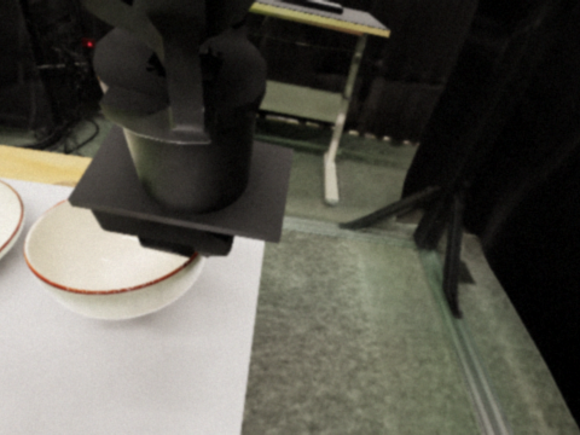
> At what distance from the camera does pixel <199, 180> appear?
145mm.
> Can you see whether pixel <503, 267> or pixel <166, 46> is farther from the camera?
Pixel <503, 267>.
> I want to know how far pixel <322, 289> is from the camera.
1120mm.
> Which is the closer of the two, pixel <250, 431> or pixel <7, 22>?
Pixel <250, 431>.
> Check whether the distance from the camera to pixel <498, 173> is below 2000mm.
Yes.
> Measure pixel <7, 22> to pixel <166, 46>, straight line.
1775mm.
